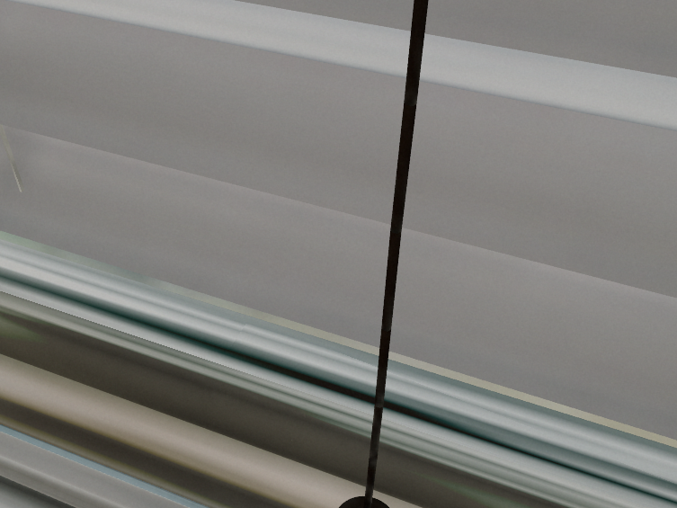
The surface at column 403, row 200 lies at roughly 0.078 metres from the camera.
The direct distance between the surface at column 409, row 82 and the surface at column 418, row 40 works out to 0.004 metres.
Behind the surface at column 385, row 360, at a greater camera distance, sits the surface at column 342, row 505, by 0.030 metres.
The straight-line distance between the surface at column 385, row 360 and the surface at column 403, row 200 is 0.026 metres.
